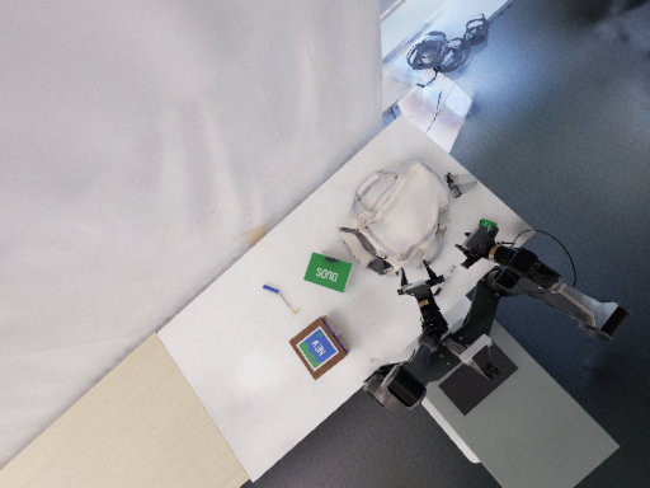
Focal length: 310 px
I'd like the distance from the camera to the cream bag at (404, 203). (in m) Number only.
1.21
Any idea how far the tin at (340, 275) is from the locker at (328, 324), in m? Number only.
0.20
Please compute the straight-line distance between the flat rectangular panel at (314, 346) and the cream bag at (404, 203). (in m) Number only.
0.63
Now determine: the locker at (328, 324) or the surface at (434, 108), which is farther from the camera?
surface at (434, 108)
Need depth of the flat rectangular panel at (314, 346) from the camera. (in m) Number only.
1.16
